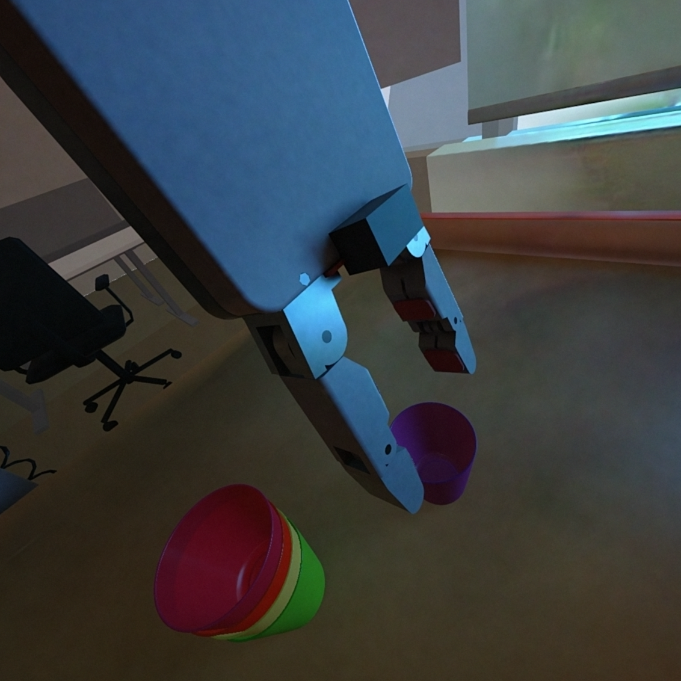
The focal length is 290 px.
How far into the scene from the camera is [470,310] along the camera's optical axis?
48.4 cm

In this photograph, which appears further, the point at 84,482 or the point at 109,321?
the point at 109,321

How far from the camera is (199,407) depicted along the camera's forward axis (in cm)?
51.9

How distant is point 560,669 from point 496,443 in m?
0.17

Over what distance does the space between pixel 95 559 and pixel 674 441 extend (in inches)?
25.64

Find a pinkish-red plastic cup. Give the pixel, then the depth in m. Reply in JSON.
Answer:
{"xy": [239, 522], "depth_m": 0.243}

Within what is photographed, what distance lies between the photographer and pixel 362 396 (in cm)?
14.8

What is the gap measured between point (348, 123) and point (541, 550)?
0.35 metres

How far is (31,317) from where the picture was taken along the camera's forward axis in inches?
52.74

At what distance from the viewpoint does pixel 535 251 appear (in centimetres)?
54.9

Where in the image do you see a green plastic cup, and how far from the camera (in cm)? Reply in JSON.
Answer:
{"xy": [302, 600], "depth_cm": 22.0}

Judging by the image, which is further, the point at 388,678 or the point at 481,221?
the point at 481,221

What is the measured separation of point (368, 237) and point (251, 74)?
0.07 meters

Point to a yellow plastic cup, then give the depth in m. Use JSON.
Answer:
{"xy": [292, 576], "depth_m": 0.204}

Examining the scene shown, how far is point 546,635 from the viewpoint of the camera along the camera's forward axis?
8.04 inches

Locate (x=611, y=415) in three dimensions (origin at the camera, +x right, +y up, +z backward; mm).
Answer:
(294, -81, -294)

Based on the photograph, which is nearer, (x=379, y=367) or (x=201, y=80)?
(x=201, y=80)

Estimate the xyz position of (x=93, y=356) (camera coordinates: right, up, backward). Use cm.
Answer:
(-130.2, -8.4, -161.7)

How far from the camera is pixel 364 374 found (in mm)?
149

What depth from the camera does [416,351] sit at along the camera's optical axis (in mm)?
453
